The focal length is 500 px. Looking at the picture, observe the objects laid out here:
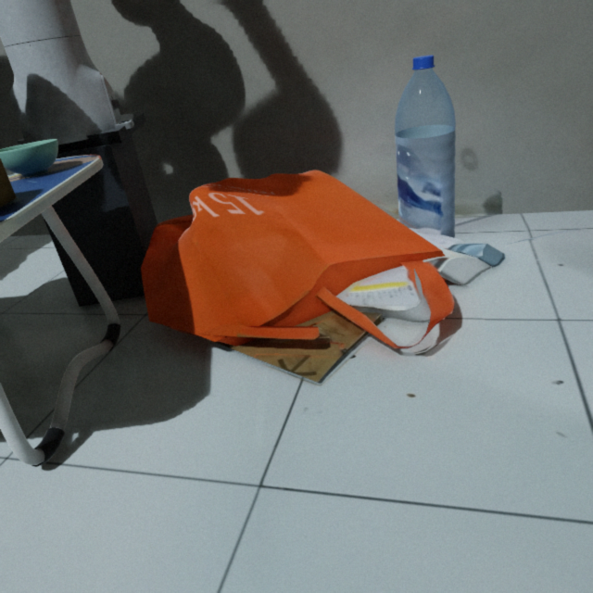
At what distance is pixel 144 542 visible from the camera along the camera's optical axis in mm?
439

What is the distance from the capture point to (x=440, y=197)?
0.796m

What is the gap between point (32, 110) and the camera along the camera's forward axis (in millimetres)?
744

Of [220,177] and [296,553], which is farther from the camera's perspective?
[220,177]

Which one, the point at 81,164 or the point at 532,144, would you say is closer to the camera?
the point at 81,164

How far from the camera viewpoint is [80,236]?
82.0 centimetres

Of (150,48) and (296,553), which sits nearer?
(296,553)

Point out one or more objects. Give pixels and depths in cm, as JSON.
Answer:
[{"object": "green bowl", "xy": [44, 156], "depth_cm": 59.4}, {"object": "white paper", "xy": [407, 302], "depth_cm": 67.4}, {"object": "orange tote bag", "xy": [272, 276], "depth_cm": 70.6}, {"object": "blue grey scrap", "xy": [492, 258], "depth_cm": 79.0}, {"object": "clear water bottle", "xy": [423, 184], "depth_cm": 78.6}]

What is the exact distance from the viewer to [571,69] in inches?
32.64

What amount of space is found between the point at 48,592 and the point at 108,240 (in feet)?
1.798

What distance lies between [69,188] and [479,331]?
0.530 meters

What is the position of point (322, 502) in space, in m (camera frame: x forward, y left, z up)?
(0.448, -0.024, -0.187)

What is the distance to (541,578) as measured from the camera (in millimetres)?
363

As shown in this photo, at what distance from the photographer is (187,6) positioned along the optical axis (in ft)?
3.060

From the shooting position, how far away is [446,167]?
0.777 m

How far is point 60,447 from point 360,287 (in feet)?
1.429

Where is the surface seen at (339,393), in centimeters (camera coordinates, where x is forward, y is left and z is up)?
(57.7, -5.0, -11.3)

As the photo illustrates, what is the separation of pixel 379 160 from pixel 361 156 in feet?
0.119
